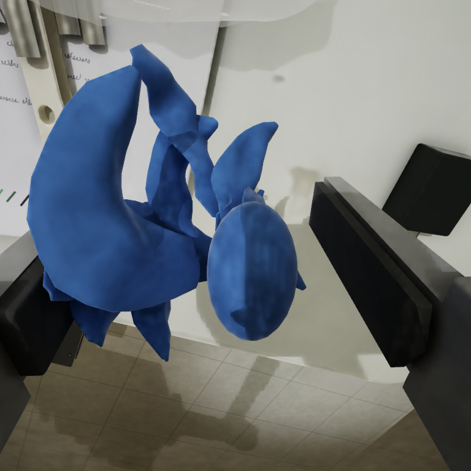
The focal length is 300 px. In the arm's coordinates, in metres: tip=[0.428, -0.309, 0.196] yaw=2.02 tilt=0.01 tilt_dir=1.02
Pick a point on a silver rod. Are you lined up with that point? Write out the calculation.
Silver rod: at (20, 29)
Going straight down, the gripper lands at: (213, 117)
Error right in the image ~ -0.084 m
Error up in the image ~ 0.044 m
Image right, in the arm's axes = (cos(yaw), sin(yaw)) = (cos(2.02), sin(2.02)) = (-0.434, 0.901)
Image up, in the arm's axes = (-sin(yaw), cos(yaw)) = (-0.901, -0.434)
Move = error right * image right + error up * image up = -0.084 * (-0.434, 0.901) + 0.044 * (-0.901, -0.434) = (-0.003, -0.095) m
New position = tip + move = (0.428, -0.309) + (-0.003, -0.095) = (0.425, -0.404) m
Length of the move = sqrt((-0.003)**2 + (-0.095)**2) = 0.095 m
Lined up (within 0.02 m)? 0.095 >= 0.02, so no
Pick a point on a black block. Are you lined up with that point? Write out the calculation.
Black block: at (437, 192)
Going straight down, the gripper lands at: (213, 117)
Error right in the image ~ 0.141 m
Error up in the image ~ -0.042 m
Image right, in the arm's axes = (cos(yaw), sin(yaw)) = (cos(2.02), sin(2.02)) = (-0.434, 0.901)
Image up, in the arm's axes = (-sin(yaw), cos(yaw)) = (-0.901, -0.434)
Move = error right * image right + error up * image up = 0.141 * (-0.434, 0.901) + (-0.042) * (-0.901, -0.434) = (-0.023, 0.145) m
New position = tip + move = (0.428, -0.309) + (-0.023, 0.145) = (0.405, -0.164) m
Length of the move = sqrt((-0.023)**2 + 0.145**2) = 0.147 m
Lined up (within 0.02 m)? 0.147 >= 0.02, so no
